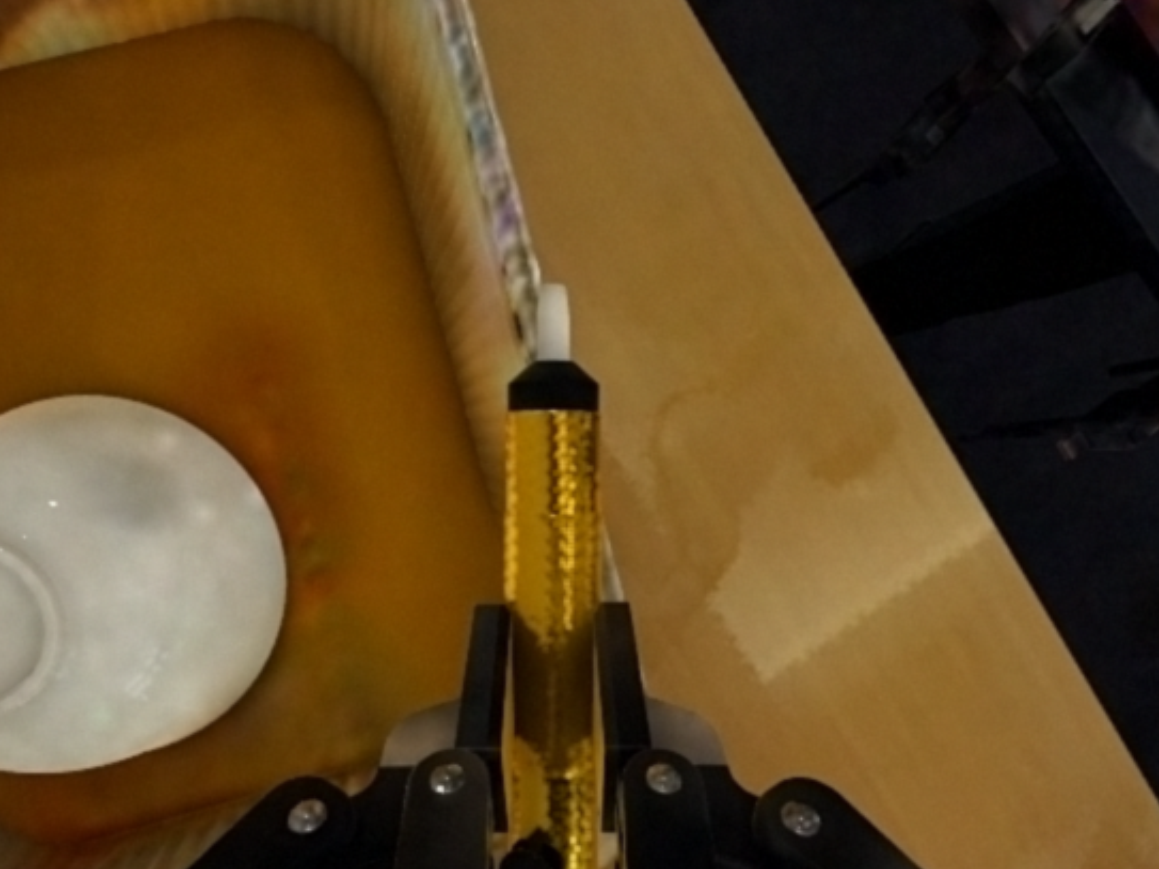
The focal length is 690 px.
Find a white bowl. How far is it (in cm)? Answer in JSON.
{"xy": [5, 611], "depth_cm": 18.0}
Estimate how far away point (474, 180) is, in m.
0.190
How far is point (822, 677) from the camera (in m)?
0.271
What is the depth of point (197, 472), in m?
0.218
